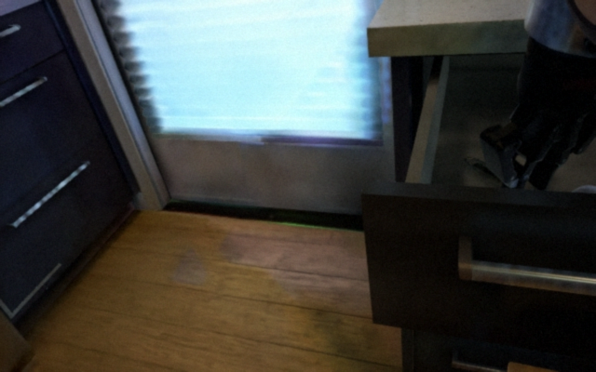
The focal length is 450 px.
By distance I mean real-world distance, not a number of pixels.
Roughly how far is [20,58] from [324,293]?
1138 millimetres

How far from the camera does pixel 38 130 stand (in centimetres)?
138.8

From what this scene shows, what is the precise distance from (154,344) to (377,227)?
1187mm

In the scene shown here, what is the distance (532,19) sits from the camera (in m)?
0.34

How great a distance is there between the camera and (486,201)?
308 millimetres

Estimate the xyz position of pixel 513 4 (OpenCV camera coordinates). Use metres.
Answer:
(0.244, -0.206, 0.513)

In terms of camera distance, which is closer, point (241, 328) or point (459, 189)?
point (459, 189)

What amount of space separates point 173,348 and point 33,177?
670 mm

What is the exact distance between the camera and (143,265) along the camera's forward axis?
1.63 meters

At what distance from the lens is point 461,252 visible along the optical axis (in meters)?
0.32

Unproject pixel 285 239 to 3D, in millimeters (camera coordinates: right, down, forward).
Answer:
(-45, 192, 1628)

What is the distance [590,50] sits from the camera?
310 millimetres

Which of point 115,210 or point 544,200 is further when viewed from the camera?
point 115,210

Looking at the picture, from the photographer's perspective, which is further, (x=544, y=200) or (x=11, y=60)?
(x=11, y=60)

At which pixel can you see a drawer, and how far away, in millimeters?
(86, 183), 1582 millimeters

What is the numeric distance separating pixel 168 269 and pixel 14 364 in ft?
1.68

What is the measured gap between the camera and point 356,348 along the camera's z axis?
1227mm

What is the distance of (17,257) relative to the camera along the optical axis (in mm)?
1345
